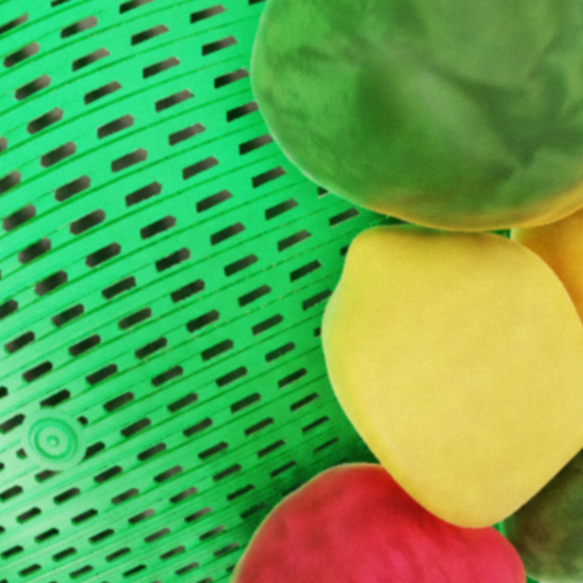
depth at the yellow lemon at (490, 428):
7.9 cm
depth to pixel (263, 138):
10.1 cm
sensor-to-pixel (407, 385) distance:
7.6 cm
